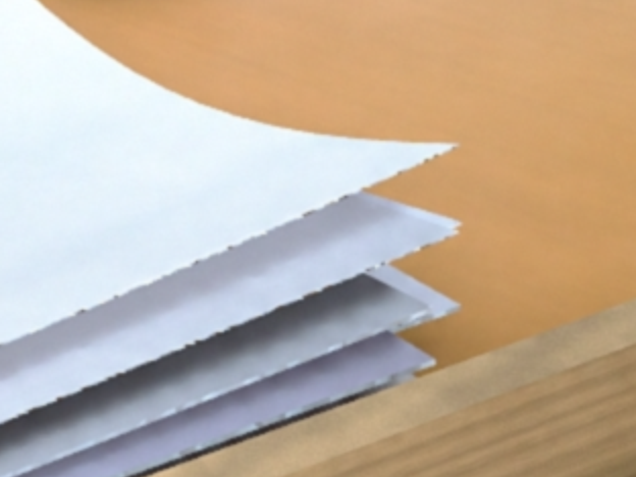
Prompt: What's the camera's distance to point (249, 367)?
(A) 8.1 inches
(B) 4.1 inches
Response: A

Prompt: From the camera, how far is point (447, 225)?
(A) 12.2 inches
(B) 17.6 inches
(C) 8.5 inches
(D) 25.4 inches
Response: C

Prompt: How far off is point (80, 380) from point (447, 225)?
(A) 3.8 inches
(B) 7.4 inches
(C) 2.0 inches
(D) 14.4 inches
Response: C

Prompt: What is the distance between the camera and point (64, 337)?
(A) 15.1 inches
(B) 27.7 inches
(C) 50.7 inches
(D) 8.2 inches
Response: D

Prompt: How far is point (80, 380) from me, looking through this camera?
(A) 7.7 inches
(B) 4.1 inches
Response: A

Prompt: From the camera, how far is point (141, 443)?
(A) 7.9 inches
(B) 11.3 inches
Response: A

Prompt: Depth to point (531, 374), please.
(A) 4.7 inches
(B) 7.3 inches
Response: B

